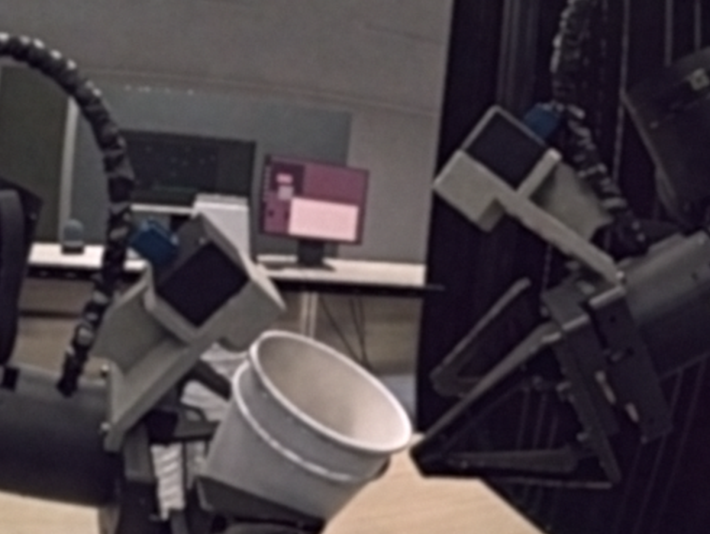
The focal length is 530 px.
**I want to know how far the point at (462, 199) is from the camera. Use mm.**
215 mm

**From this vantage point, how far off is the point at (657, 232), in mm?**
1113 mm

**How far back from the lens is the point at (504, 507), in mm?**
638 mm

**which one closer to camera, the point at (617, 348) or the point at (544, 126)?**
the point at (617, 348)

